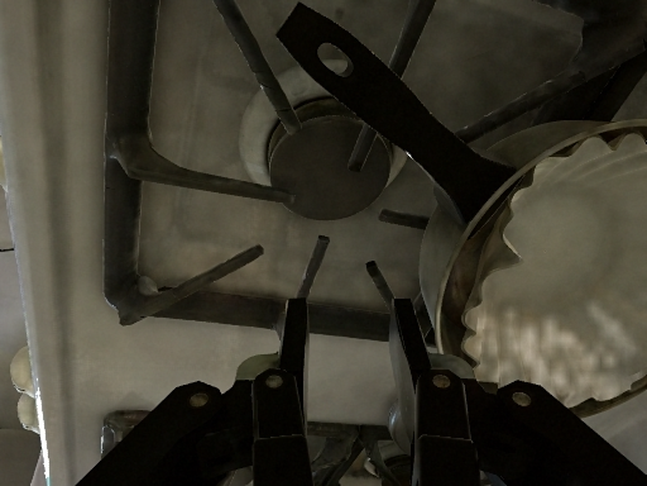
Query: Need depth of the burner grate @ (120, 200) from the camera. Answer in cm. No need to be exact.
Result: 27 cm.
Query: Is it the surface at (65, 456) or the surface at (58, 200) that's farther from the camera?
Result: The surface at (65, 456).
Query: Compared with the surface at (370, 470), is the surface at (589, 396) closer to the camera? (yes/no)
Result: Yes.
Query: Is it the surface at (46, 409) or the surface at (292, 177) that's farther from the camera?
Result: The surface at (46, 409).
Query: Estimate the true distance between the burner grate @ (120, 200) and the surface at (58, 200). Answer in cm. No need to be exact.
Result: 4 cm.
